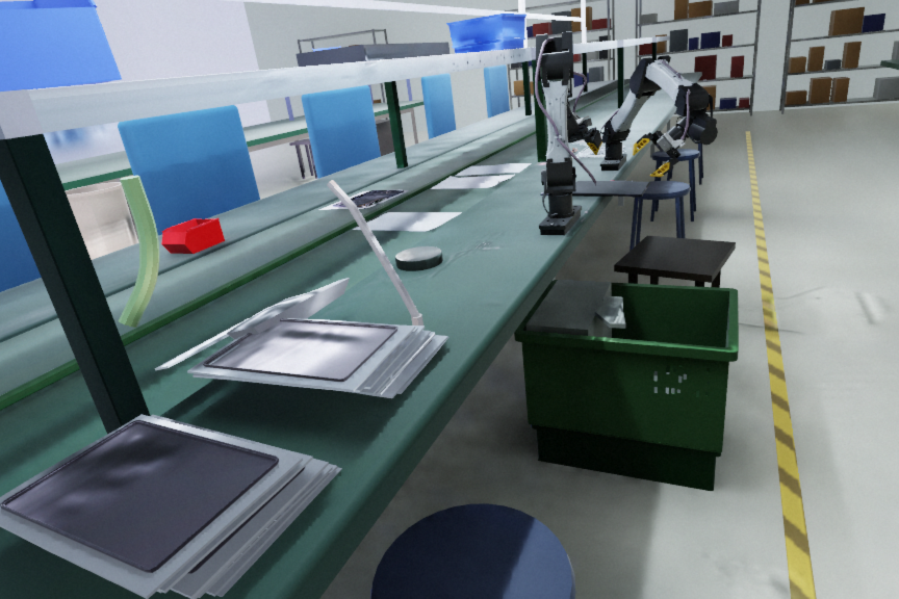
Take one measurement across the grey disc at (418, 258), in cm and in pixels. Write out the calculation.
Real size ~ 11.0 cm
Edges: (395, 262), (442, 254)
Size in pixels = sqrt((442 - 395)**2 + (262 - 254)**2) = 48 px
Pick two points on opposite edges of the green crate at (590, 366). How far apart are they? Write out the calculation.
Real size ~ 53.6 cm
Edges: (515, 338), (728, 371)
Size in pixels = sqrt((728 - 515)**2 + (371 - 338)**2) = 216 px
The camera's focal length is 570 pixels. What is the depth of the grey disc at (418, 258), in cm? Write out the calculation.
Distance from the camera = focal length * real size / size in pixels = 570 * 11.0 / 48 = 130.6 cm
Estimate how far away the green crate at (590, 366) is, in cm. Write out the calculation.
Distance from the camera = focal length * real size / size in pixels = 570 * 53.6 / 216 = 141.4 cm
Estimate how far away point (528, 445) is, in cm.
182.7
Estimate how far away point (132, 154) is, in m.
2.042
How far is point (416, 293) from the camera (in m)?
1.182
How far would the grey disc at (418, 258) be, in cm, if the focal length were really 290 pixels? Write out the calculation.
Distance from the camera = focal length * real size / size in pixels = 290 * 11.0 / 48 = 66.5 cm
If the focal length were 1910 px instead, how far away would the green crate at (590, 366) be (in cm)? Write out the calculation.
Distance from the camera = focal length * real size / size in pixels = 1910 * 53.6 / 216 = 474.0 cm
